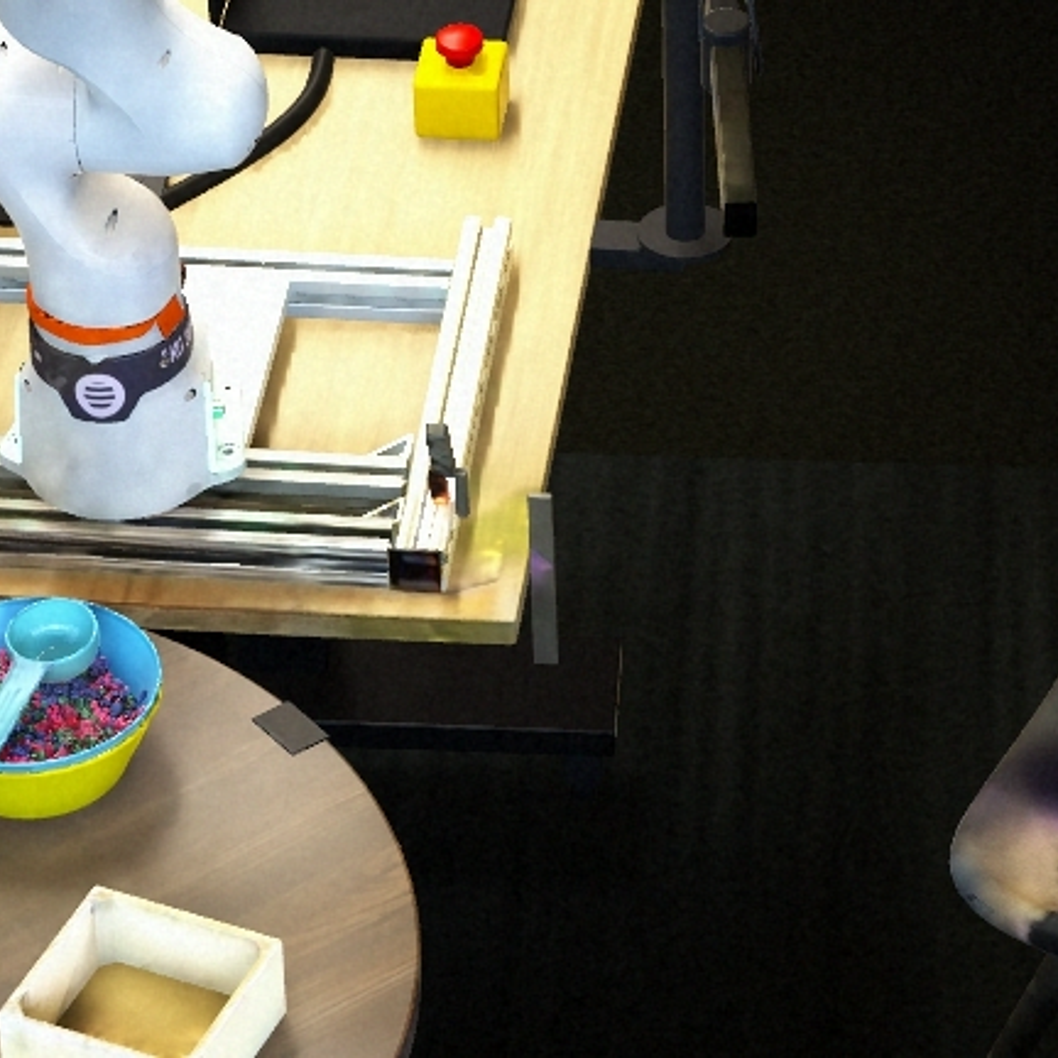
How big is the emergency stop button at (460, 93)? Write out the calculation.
Physical size ≈ 9.3 cm
Edge pixels: (459, 139), (464, 24)
Size in the image = √((464 − 459)² + (139 − 24)²) = 115 px
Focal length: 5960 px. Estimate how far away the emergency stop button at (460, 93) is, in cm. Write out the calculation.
Depth = focal length × physical size / size in the image = 5960 × 9.3 / 115 = 482.0 cm
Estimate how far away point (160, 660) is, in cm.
399.6
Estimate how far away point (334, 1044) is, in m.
3.687
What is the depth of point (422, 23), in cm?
493.9
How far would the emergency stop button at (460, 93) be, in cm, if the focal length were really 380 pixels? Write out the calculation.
Depth = focal length × physical size / size in the image = 380 × 9.3 / 115 = 30.7 cm
